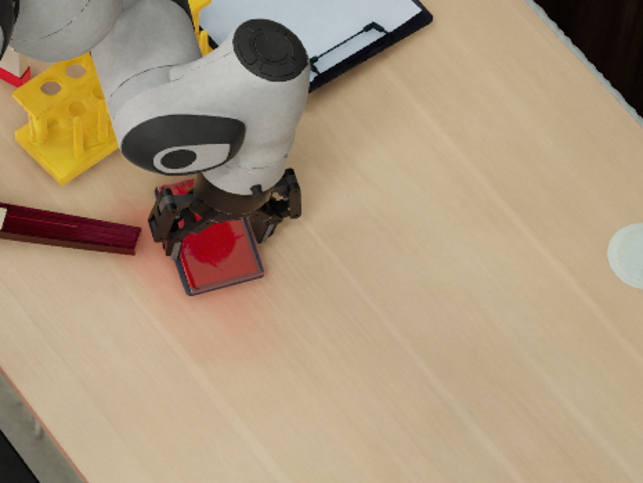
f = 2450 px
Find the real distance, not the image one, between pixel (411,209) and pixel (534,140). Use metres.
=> 0.16 m
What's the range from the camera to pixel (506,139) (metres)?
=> 2.52 m
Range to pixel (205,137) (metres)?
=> 2.15 m
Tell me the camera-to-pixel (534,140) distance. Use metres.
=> 2.52 m
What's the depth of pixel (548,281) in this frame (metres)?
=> 2.44 m
